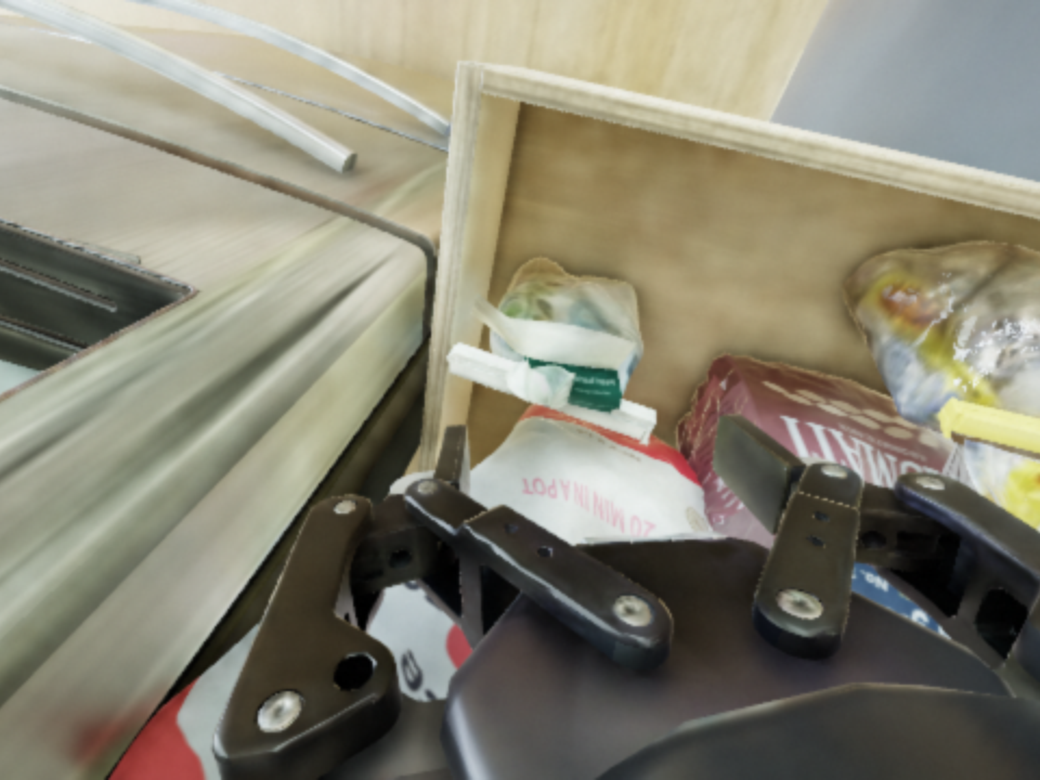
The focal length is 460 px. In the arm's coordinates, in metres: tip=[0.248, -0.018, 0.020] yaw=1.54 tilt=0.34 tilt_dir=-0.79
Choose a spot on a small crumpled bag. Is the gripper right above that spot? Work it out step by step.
Small crumpled bag: pixel (551, 332)
Spot straight below the gripper: (591, 365)
Gap right in the picture ≈ -0.019 m
Gap up in the picture ≈ 0.016 m
Picture right, in the arm's axes = (cos(yaw), sin(yaw)) = (cos(1.54), sin(1.54)) = (0.031, 1.000)
Picture up, in the arm's axes = (-sin(yaw), cos(yaw)) = (-1.000, 0.031)
Move = gap right × picture right + gap up × picture up = -0.019 × (0.031, 1.000) + 0.016 × (-1.000, 0.031) = (-0.017, -0.019) m
Goal = tip + move = (0.248, -0.018) + (-0.017, -0.019) = (0.231, -0.037) m
Distance to move = √((-0.017)² + (-0.019)²) = 0.025 m
Lined up (within 0.02 m)? 0.025 ≥ 0.02, so no
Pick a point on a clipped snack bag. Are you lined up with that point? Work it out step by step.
Clipped snack bag: pixel (947, 308)
Spot straight below the gripper: (591, 365)
Gap right in the picture ≈ 0.161 m
Gap up in the picture ≈ 0.013 m
Picture right, in the arm's axes = (cos(yaw), sin(yaw)) = (cos(1.54), sin(1.54)) = (0.031, 1.000)
Picture up, in the arm's axes = (-sin(yaw), cos(yaw)) = (-1.000, 0.031)
Move = gap right × picture right + gap up × picture up = 0.161 × (0.031, 1.000) + 0.013 × (-1.000, 0.031) = (-0.008, 0.161) m
Goal = tip + move = (0.248, -0.018) + (-0.008, 0.161) = (0.240, 0.143) m
Distance to move = √((-0.008)² + 0.161²) = 0.161 m
Lined up (within 0.02 m)? 0.161 ≥ 0.02, so no
